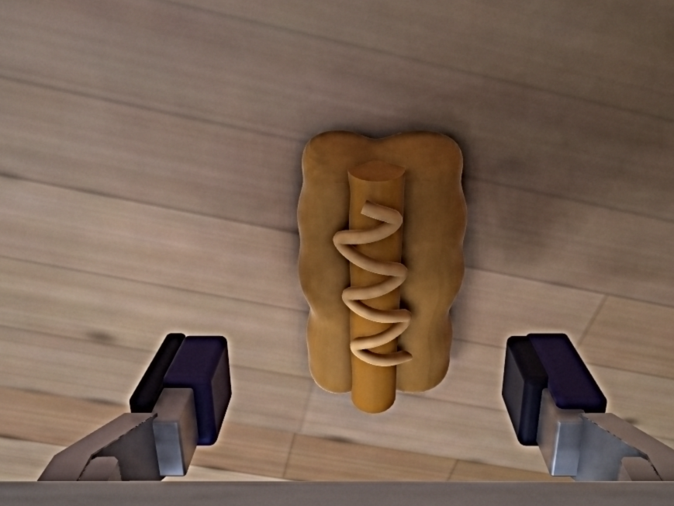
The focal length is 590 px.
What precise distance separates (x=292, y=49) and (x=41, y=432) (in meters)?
0.20

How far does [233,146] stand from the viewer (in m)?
0.18

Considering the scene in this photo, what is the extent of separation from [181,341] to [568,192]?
0.12 metres

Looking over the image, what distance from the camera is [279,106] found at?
172 mm

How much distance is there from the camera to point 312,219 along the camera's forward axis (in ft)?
0.57

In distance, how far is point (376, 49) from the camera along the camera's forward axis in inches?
6.33

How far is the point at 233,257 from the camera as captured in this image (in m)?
0.20

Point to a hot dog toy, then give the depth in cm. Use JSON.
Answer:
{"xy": [365, 332], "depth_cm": 18.6}

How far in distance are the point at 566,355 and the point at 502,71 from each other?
0.08 metres

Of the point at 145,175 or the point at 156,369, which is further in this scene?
the point at 145,175

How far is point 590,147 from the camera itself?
17.5cm

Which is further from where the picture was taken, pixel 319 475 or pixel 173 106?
pixel 319 475

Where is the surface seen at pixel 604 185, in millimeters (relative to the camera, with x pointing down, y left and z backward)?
(-21, -85, -182)

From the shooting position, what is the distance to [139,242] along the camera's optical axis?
202mm

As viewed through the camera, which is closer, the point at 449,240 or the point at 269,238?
the point at 449,240

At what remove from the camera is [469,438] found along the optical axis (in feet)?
0.83

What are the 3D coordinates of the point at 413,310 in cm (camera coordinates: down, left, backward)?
(1.8, -2.4, -18.8)

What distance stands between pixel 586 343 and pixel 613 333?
0.034 ft
